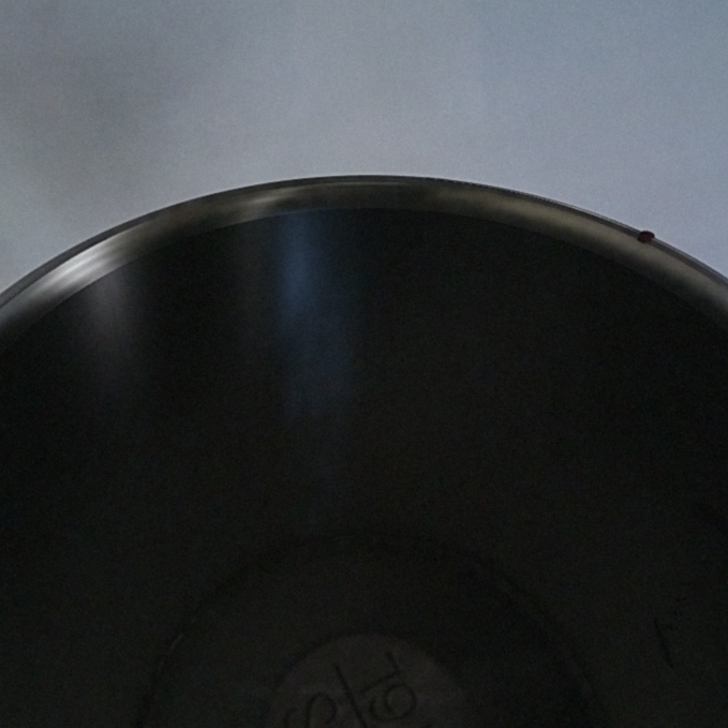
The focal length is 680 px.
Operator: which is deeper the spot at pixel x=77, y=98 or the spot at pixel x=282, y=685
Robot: The spot at pixel x=77, y=98
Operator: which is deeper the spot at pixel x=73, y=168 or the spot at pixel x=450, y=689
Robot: The spot at pixel x=73, y=168
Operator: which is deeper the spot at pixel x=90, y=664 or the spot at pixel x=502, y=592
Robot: The spot at pixel x=502, y=592
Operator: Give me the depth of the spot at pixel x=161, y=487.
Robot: 10.3 cm
